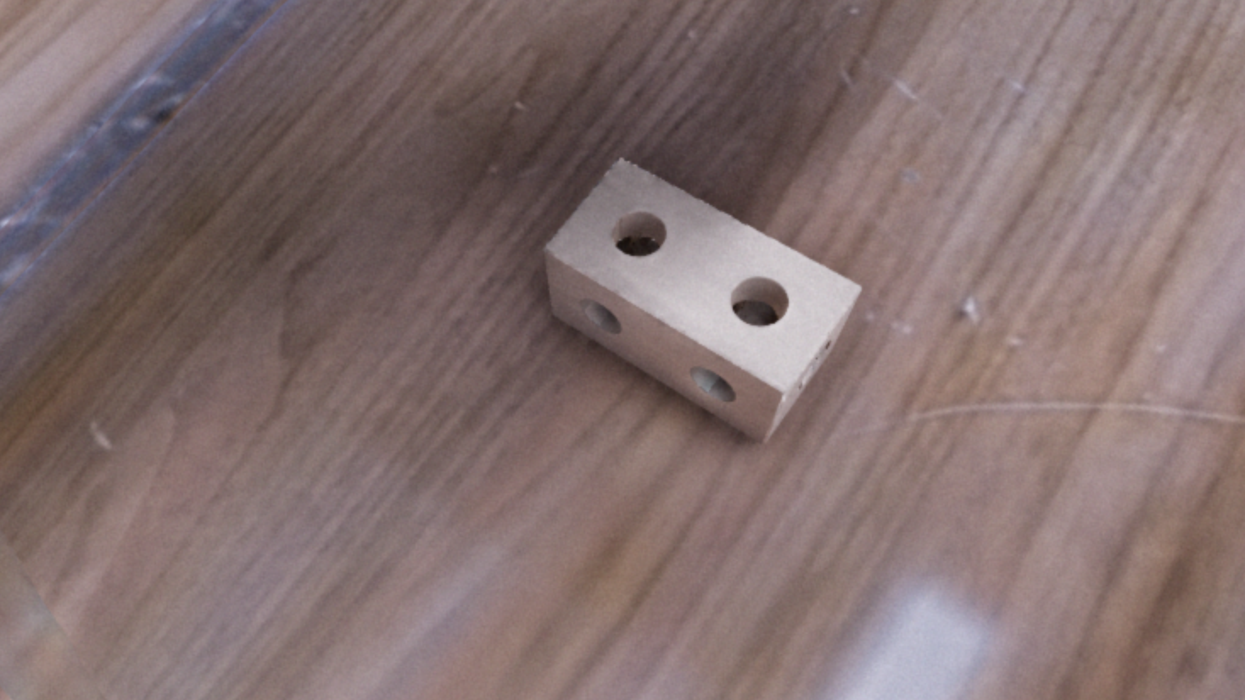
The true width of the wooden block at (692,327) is 0.040 m.
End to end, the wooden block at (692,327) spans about 0.062 m.
